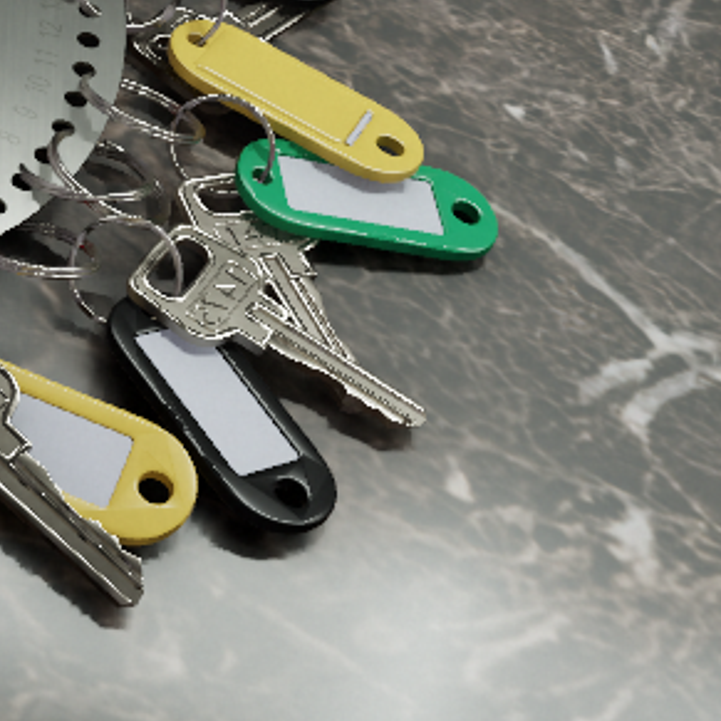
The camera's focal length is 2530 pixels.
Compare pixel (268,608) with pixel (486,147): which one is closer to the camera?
Closer: pixel (268,608)
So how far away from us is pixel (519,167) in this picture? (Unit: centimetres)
Roughly 46.4 centimeters from the viewpoint.
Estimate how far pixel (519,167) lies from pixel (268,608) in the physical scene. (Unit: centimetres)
12.2 centimeters
